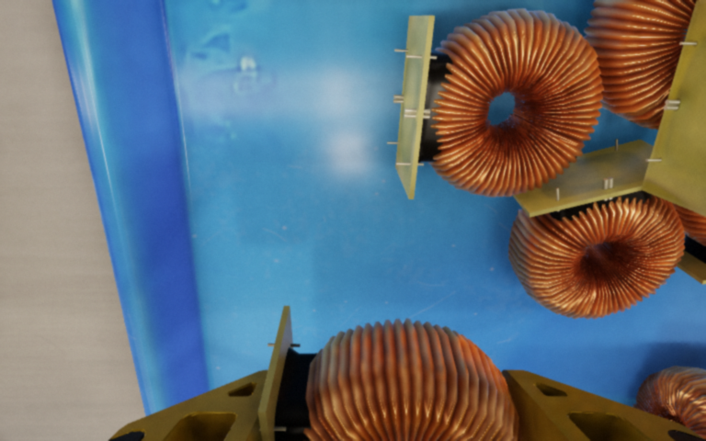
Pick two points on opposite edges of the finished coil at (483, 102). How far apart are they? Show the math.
Physical size ≈ 5.7 cm
Edges: (400, 105), (600, 100)
Size in the image = √((600 - 400)² + (105 - 100)²) = 200 px
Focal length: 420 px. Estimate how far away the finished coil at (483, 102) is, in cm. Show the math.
Depth = focal length · physical size / size in the image = 420 · 5.7 / 200 = 12.0 cm
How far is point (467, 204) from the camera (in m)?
0.160
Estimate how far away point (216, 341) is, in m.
0.190
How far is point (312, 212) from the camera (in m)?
0.162
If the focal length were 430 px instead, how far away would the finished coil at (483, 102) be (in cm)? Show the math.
Depth = focal length · physical size / size in the image = 430 · 5.7 / 200 = 12.3 cm
